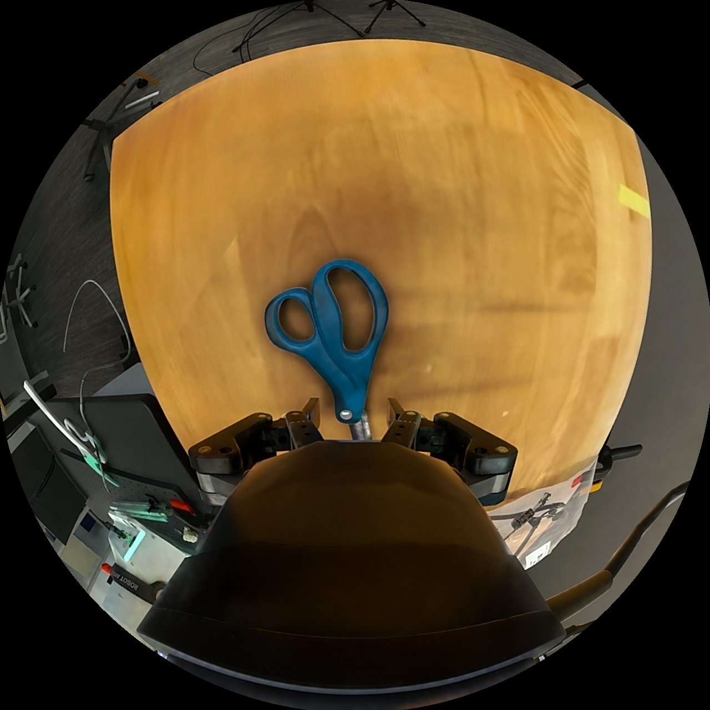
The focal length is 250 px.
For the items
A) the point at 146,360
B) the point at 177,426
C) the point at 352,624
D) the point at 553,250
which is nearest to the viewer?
the point at 352,624

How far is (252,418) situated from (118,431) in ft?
1.060

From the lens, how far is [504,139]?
0.360 feet

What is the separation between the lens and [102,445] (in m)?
0.254

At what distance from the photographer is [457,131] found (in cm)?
11.2

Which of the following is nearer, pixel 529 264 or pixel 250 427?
pixel 250 427

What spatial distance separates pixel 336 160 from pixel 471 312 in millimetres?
142

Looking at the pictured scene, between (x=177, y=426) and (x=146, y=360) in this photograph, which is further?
(x=177, y=426)

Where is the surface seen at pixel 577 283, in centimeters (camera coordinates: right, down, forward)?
(19.9, -6.4, 15.1)

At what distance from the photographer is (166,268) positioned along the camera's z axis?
5.93 inches

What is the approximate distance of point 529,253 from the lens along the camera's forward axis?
145 millimetres

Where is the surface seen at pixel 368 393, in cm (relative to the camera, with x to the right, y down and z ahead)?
(1.1, 3.0, 19.2)

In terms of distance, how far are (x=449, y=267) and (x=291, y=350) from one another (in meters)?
0.123

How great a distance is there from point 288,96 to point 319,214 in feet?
0.343

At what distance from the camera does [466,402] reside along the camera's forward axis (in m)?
0.196

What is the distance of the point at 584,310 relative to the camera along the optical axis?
0.160 m

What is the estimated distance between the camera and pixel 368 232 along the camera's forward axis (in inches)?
5.74
